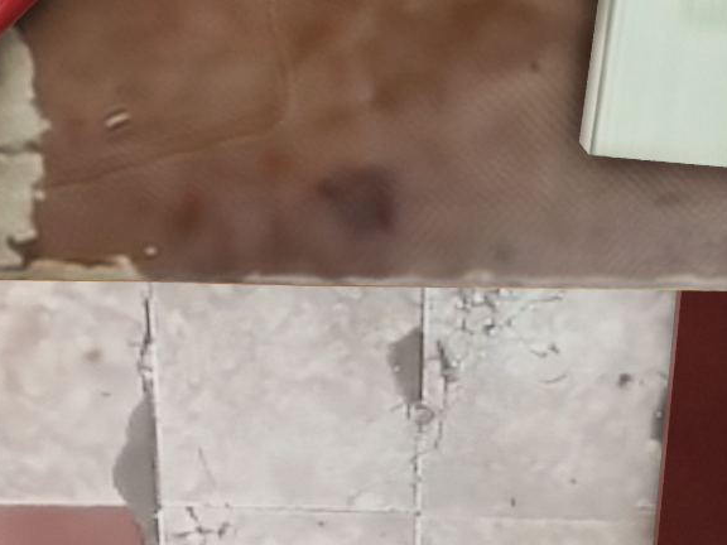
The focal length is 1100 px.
1. Measure how far point (x=299, y=128) sits above or below the gripper's centerline in the wrist view.
69 mm down.
2. Compared with the jaws, is point (x=295, y=77) on the left or the right?
Left.
3. Gripper aimed at point (x=574, y=41), within 40 mm?
Nope.
4. What lateral offset separates point (x=299, y=128) from the gripper's fingertips?
30 mm left.
5. Distance from the jaw tips to point (x=299, y=128) along the approach axis?
Approx. 196 mm.
6. By how much should the gripper move forward to bring its tips level with point (x=295, y=77)?
Approx. 198 mm.
7. Forward gap along the gripper's axis between gripper tips and point (x=574, y=41)?
Approx. 199 mm.
